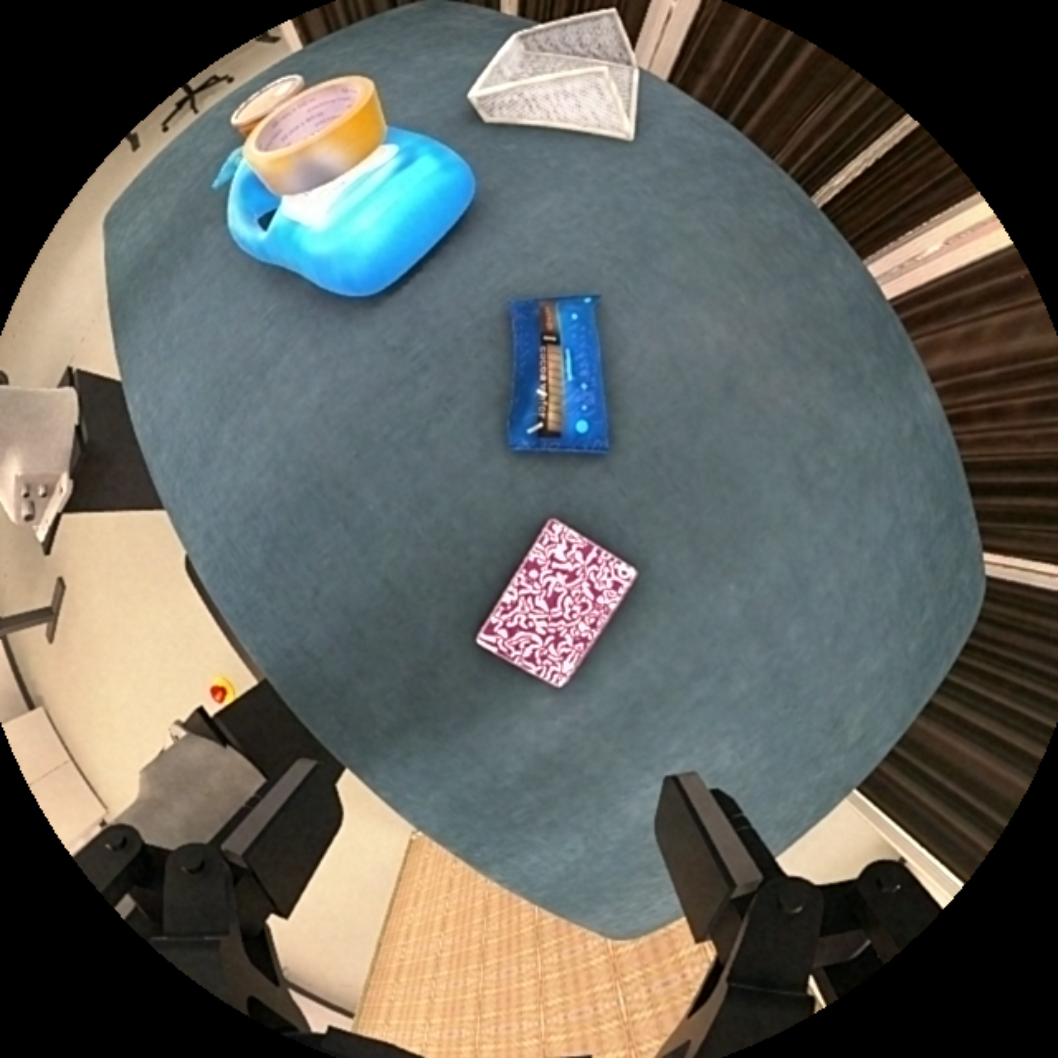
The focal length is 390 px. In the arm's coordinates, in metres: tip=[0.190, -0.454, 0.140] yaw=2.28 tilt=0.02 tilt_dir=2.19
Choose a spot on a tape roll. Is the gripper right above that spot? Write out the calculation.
Tape roll: at (352, 142)
Where the gripper would land: (509, 622)
Offset right in the picture ~ -0.098 m
Offset up in the picture ~ 0.302 m
Picture right, in the arm's axes = (cos(yaw), sin(yaw)) = (cos(2.28), sin(2.28)) = (-0.651, 0.759)
Picture up, in the arm's axes = (-sin(yaw), cos(yaw)) = (-0.759, -0.651)
Move = offset right * picture right + offset up * picture up = -0.098 * (-0.651, 0.759) + 0.302 * (-0.759, -0.651) = (-0.165, -0.271) m
Target = tip + move = (0.190, -0.454) + (-0.165, -0.271) = (0.025, -0.725) m
Distance to move = sqrt((-0.165)**2 + (-0.271)**2) = 0.317 m
Lined up (within 0.02 m)? 0.317 >= 0.02, so no
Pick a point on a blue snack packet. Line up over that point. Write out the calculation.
Blue snack packet: at (559, 371)
Where the gripper would land: (509, 622)
Offset right in the picture ~ 0.031 m
Offset up in the picture ~ 0.153 m
Picture right, in the arm's axes = (cos(yaw), sin(yaw)) = (cos(2.28), sin(2.28)) = (-0.651, 0.759)
Picture up, in the arm's axes = (-sin(yaw), cos(yaw)) = (-0.759, -0.651)
Move = offset right * picture right + offset up * picture up = 0.031 * (-0.651, 0.759) + 0.153 * (-0.759, -0.651) = (-0.136, -0.076) m
Target = tip + move = (0.190, -0.454) + (-0.136, -0.076) = (0.054, -0.530) m
Distance to move = sqrt((-0.136)**2 + (-0.076)**2) = 0.156 m
Lined up before moving (within 0.02 m)? 0.156 >= 0.02, so no
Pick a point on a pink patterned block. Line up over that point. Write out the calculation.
Pink patterned block: at (584, 597)
Where the gripper would land: (509, 622)
Offset right in the picture ~ 0.046 m
Offset up in the picture ~ 0.015 m
Picture right, in the arm's axes = (cos(yaw), sin(yaw)) = (cos(2.28), sin(2.28)) = (-0.651, 0.759)
Picture up, in the arm's axes = (-sin(yaw), cos(yaw)) = (-0.759, -0.651)
Move = offset right * picture right + offset up * picture up = 0.046 * (-0.651, 0.759) + 0.015 * (-0.759, -0.651) = (-0.041, 0.025) m
Target = tip + move = (0.190, -0.454) + (-0.041, 0.025) = (0.149, -0.429) m
Distance to move = sqrt((-0.041)**2 + 0.025**2) = 0.048 m
Lined up before moving (within 0.02 m)? 0.048 >= 0.02, so no
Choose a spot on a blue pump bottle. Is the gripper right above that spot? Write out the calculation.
Blue pump bottle: at (405, 171)
Where the gripper would land: (509, 622)
Offset right in the picture ~ -0.065 m
Offset up in the picture ~ 0.282 m
Picture right, in the arm's axes = (cos(yaw), sin(yaw)) = (cos(2.28), sin(2.28)) = (-0.651, 0.759)
Picture up, in the arm's axes = (-sin(yaw), cos(yaw)) = (-0.759, -0.651)
Move = offset right * picture right + offset up * picture up = -0.065 * (-0.651, 0.759) + 0.282 * (-0.759, -0.651) = (-0.172, -0.233) m
Target = tip + move = (0.190, -0.454) + (-0.172, -0.233) = (0.018, -0.687) m
Distance to move = sqrt((-0.172)**2 + (-0.233)**2) = 0.290 m
Lined up (within 0.02 m)? 0.290 >= 0.02, so no
